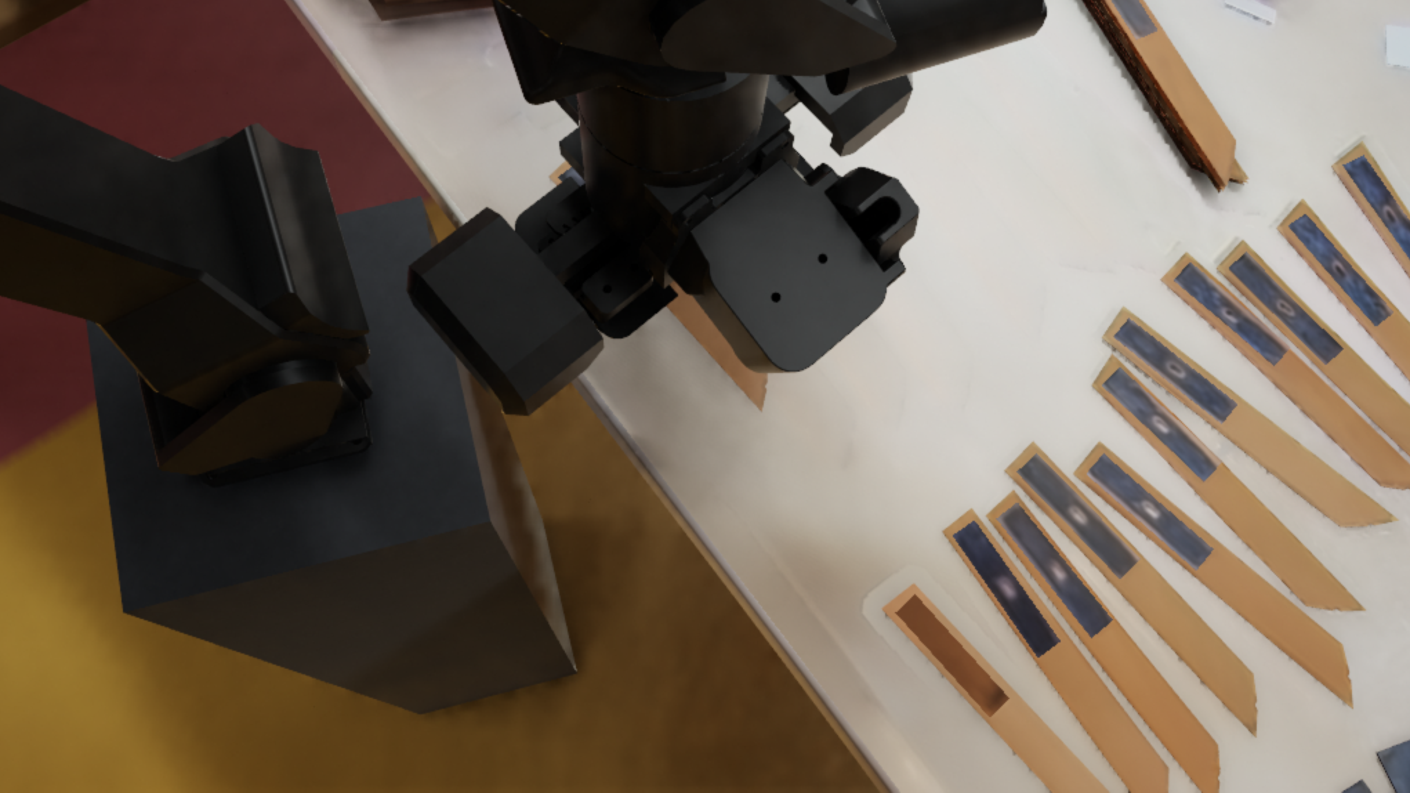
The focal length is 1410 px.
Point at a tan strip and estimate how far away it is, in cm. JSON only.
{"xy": [1104, 637], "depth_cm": 53.2}
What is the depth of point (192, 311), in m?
0.400
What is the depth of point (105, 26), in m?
1.449
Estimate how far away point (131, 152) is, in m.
0.385
